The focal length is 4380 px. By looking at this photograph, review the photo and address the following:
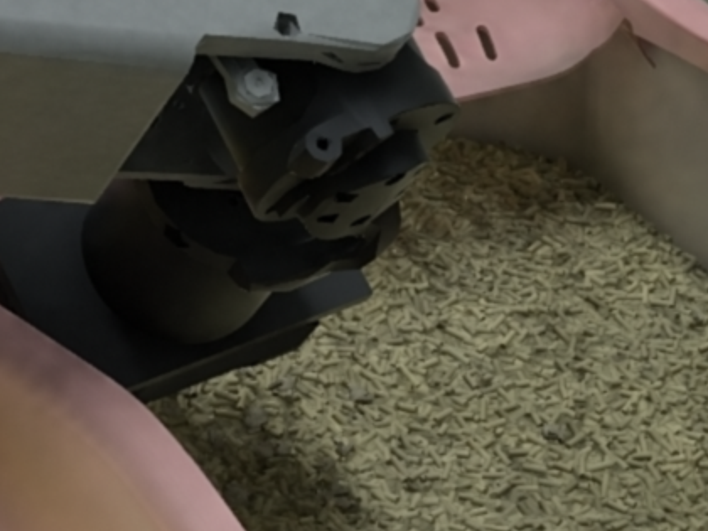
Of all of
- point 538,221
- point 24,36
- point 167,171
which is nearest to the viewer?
point 24,36

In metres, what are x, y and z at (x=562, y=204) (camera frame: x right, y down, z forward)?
(0.069, -0.020, 1.458)

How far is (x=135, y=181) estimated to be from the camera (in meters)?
1.197

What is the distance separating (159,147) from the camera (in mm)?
1174

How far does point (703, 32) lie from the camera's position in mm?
1364

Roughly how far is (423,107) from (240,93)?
0.052 meters

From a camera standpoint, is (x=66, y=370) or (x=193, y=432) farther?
(x=193, y=432)

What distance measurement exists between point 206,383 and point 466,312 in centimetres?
9.1

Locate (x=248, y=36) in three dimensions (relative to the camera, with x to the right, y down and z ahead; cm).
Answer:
(-2.7, -5.8, 110.1)

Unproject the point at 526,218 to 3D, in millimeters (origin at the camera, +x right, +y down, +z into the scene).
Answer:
(57, -16, 1454)

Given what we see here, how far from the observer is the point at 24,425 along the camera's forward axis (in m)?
1.180

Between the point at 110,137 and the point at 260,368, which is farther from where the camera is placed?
the point at 260,368

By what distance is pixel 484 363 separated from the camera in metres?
1.391

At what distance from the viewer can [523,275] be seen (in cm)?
142.5

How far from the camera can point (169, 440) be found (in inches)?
44.88

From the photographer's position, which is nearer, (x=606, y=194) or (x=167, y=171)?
(x=167, y=171)

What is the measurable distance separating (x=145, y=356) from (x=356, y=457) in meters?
0.128

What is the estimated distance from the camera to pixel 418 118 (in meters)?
1.139

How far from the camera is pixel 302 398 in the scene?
1.371 meters

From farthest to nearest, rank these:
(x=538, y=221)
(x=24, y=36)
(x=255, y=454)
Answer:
1. (x=538, y=221)
2. (x=255, y=454)
3. (x=24, y=36)

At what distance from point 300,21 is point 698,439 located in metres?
0.306

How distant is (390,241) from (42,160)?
0.103m

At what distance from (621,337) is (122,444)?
0.988 ft
